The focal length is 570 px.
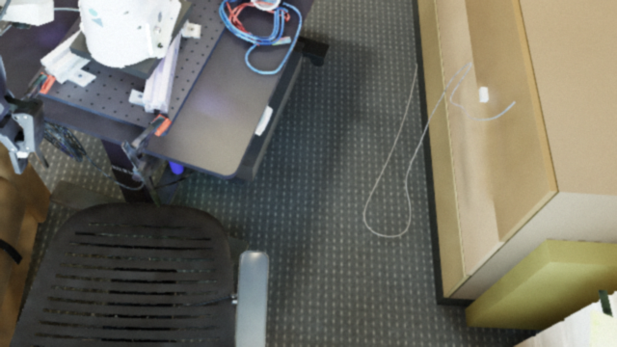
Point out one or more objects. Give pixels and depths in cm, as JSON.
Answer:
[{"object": "black chair", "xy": [132, 312], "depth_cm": 126.3}]

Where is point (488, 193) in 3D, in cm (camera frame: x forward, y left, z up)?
(136.4, -43.1, -4.7)

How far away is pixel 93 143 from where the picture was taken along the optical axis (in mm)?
1894

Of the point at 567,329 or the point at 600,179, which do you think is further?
the point at 567,329

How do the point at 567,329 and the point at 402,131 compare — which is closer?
the point at 567,329

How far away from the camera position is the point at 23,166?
67.1 cm

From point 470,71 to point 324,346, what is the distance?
0.88 m

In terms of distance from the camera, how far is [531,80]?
1.19m

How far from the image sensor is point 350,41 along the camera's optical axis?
2.20m

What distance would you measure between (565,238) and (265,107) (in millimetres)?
715

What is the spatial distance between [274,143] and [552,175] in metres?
1.06

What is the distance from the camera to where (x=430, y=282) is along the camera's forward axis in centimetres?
175.7

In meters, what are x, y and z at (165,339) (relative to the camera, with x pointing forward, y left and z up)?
(1.270, 0.320, -0.371)

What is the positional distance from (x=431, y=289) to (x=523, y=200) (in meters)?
0.66

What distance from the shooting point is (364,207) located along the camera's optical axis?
186.3 cm

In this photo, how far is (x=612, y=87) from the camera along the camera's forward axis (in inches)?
47.14

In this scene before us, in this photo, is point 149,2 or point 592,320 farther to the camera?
point 149,2

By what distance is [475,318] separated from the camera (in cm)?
163.2
